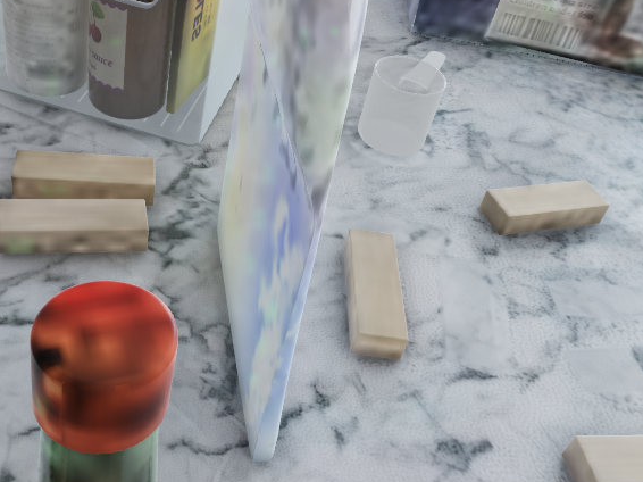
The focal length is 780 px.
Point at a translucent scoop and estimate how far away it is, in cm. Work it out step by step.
Pixel: (387, 123)
Endpoints: (388, 154), (415, 57)
Apparent size = sqrt((415 - 388)**2 + (154 - 57)**2) = 101 px
Real size ~ 6.6 cm
Depth = focal length * real size / apparent size = 780 * 6.6 / 101 = 51.0 cm
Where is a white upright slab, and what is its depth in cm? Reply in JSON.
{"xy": [274, 221], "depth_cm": 29.1}
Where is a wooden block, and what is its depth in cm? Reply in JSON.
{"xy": [628, 472], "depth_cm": 33.2}
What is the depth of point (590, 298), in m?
0.435
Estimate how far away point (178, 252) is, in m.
0.411
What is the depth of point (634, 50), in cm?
63.1
